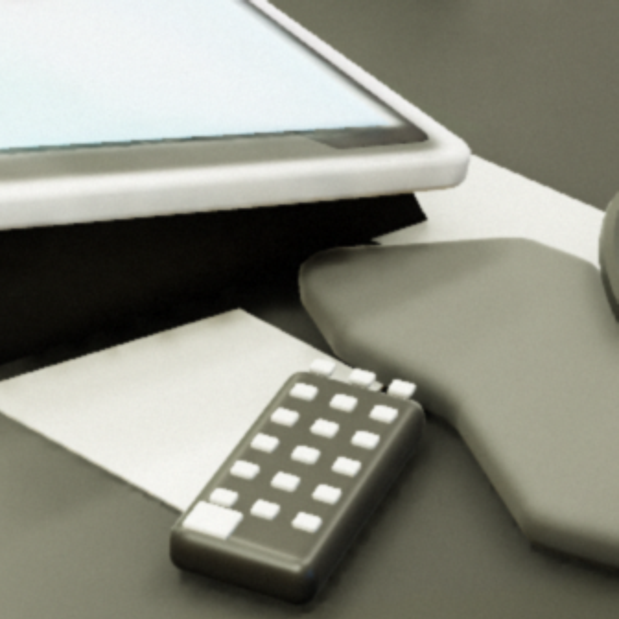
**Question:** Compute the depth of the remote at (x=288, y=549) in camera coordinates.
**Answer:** 657 millimetres.

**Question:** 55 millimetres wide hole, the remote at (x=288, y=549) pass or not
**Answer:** Yep.

